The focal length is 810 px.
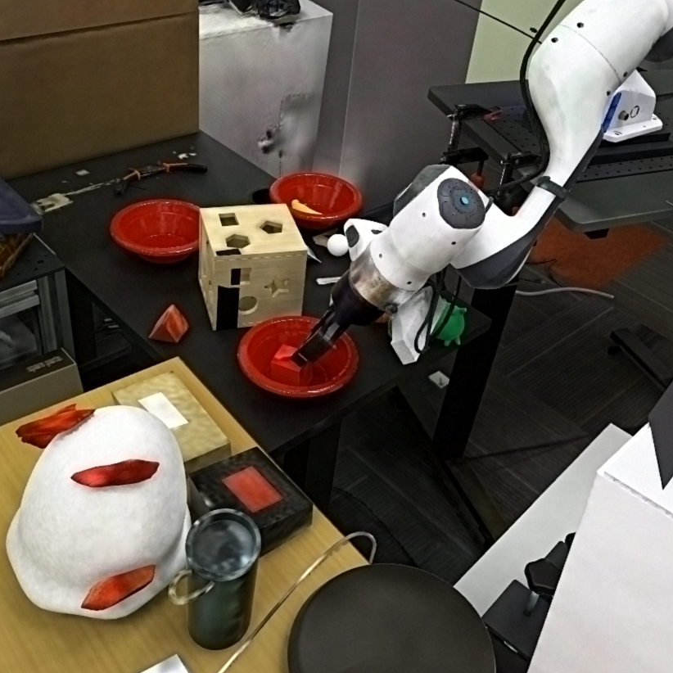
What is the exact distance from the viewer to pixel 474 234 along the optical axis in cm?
94.7

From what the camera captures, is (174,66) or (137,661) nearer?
(137,661)

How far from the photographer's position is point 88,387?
218.8 centimetres

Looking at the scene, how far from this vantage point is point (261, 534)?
914mm

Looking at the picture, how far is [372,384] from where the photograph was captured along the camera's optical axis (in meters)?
1.229

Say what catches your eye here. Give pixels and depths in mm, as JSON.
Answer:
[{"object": "empty red bowl", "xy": [155, 228], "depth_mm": 1476}, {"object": "large cardboard box", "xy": [87, 50], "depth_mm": 1533}, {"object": "dark cylinder", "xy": [209, 574], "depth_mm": 773}, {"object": "wooden shape sorter cube", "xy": [268, 251], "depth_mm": 1224}]

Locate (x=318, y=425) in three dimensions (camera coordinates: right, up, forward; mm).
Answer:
(-26, -126, 1158)

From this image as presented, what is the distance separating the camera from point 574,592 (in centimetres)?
76.2

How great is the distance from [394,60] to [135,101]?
127.3 centimetres

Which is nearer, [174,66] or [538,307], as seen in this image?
[174,66]

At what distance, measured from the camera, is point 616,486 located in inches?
26.86

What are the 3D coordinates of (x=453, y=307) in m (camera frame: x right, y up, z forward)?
(0.172, 0.043, 1.193)

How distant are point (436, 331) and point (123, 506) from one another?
568 mm

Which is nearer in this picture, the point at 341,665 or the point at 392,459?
the point at 341,665

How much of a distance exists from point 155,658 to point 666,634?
49.4 centimetres

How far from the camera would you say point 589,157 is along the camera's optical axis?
100.5 cm

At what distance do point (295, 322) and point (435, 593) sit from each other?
0.508 meters

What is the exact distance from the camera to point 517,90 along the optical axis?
5.511ft
